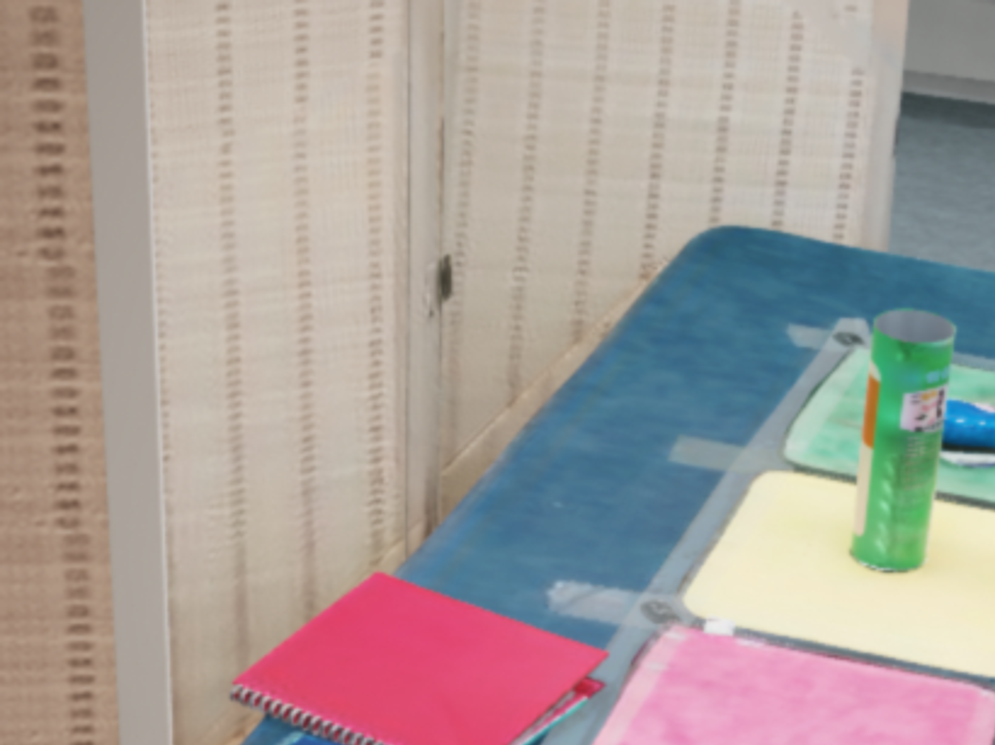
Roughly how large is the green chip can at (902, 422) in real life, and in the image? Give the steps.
Real size ≈ 21.7 cm
Opposite edges: (885, 572), (916, 310)
Apparent size = √((916 - 885)² + (572 - 310)²) = 264 px
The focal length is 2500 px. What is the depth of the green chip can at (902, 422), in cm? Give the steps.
Distance = focal length × real size / apparent size = 2500 × 21.7 / 264 = 205.5 cm
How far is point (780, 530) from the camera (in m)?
2.129
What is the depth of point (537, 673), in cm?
186.1
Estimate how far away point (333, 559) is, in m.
2.335
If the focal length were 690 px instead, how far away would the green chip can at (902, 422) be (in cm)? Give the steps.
Distance = focal length × real size / apparent size = 690 × 21.7 / 264 = 56.7 cm
